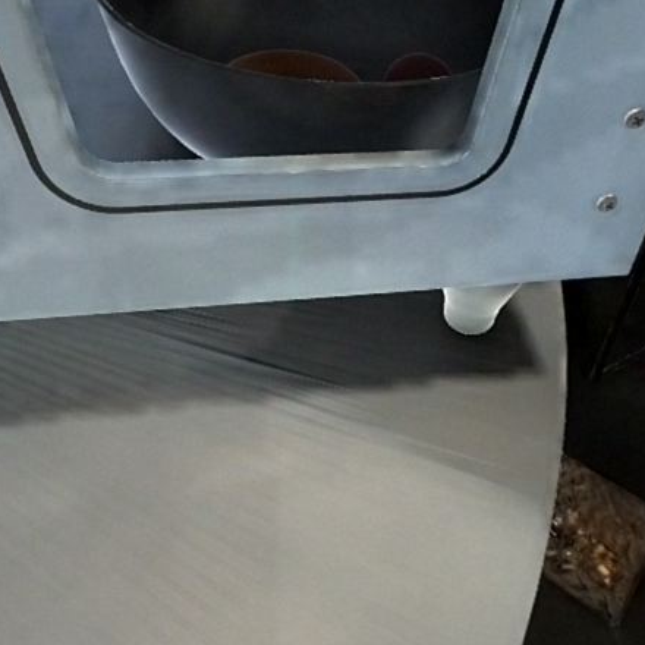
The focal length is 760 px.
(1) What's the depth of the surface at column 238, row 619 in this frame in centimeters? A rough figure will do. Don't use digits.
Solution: twenty-five centimetres
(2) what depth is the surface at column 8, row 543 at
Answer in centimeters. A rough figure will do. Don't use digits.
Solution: twenty-seven centimetres
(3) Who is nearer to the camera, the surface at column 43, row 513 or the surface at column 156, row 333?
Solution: the surface at column 43, row 513
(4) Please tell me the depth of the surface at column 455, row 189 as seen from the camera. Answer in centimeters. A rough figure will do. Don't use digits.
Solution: twenty-three centimetres
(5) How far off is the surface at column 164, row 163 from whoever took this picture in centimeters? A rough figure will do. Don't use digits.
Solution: twenty-two centimetres
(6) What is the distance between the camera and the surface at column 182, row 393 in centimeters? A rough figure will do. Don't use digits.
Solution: thirty-one centimetres
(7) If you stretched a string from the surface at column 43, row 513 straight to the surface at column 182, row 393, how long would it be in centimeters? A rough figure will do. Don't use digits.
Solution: six centimetres
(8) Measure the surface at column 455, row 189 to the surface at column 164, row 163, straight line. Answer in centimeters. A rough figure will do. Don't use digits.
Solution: nine centimetres
